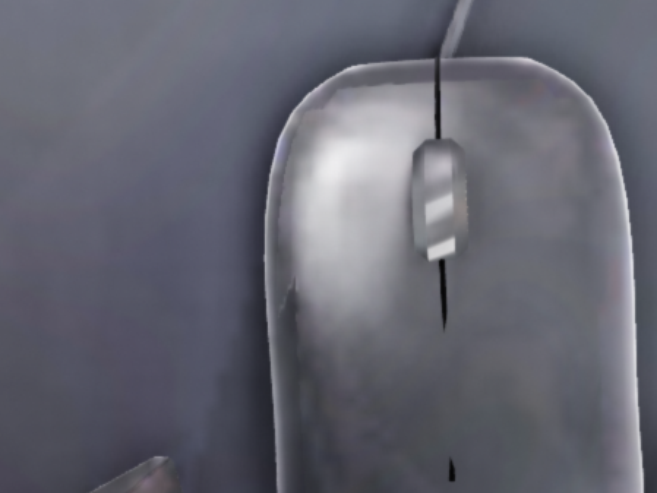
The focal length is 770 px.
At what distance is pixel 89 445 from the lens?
14.6 cm

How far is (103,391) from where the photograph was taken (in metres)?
0.144

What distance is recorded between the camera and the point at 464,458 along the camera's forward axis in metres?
0.095

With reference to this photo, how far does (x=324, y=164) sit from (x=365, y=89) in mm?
13

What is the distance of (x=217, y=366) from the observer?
0.139 meters

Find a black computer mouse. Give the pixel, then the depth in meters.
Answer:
[455,394], 0.096 meters

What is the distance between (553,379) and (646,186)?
0.146 feet

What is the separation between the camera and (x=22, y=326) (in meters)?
0.146

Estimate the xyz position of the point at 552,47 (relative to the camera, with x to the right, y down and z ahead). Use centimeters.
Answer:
(3.7, -3.3, 12.2)

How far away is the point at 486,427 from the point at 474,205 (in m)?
0.029

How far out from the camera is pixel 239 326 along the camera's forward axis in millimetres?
137

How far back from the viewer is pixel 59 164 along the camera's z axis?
0.460 feet

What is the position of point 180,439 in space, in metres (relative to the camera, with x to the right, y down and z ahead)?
(-0.028, 0.036, 0.142)

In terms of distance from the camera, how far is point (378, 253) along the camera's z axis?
0.102 meters
